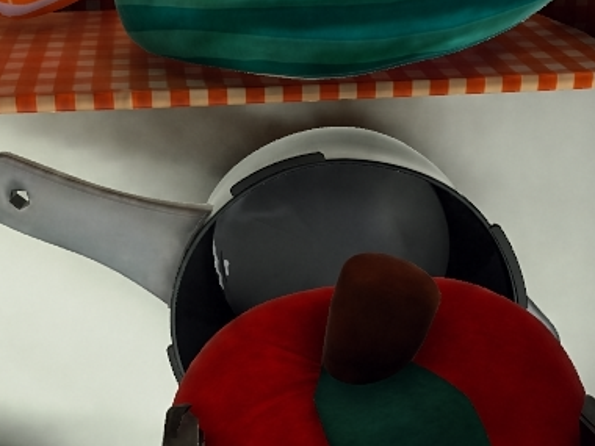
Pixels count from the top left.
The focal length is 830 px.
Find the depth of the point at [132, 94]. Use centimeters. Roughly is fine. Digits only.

23

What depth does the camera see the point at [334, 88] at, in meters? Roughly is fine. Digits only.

0.24

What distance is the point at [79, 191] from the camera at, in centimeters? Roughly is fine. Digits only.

27

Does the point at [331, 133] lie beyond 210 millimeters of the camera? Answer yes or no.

Yes

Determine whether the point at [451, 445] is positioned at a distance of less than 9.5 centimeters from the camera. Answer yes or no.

No

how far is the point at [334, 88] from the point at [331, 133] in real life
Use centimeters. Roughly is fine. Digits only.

7

